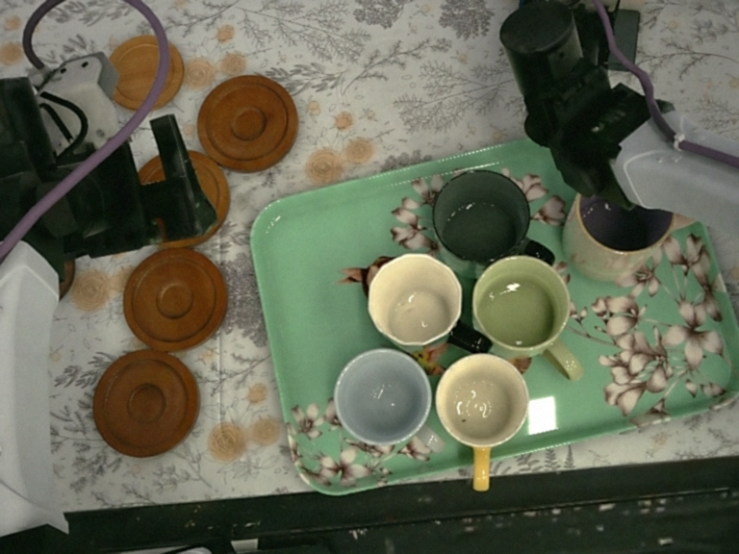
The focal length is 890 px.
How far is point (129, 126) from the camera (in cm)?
55.6
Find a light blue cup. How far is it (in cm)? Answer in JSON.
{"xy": [396, 391], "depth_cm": 86.1}
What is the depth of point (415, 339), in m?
0.884
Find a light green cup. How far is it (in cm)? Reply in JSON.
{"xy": [513, 311], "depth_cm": 88.4}
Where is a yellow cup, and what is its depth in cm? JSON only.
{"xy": [489, 402], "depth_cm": 86.6}
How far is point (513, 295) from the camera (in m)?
0.888
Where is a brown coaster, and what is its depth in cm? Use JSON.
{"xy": [248, 133], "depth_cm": 95.8}
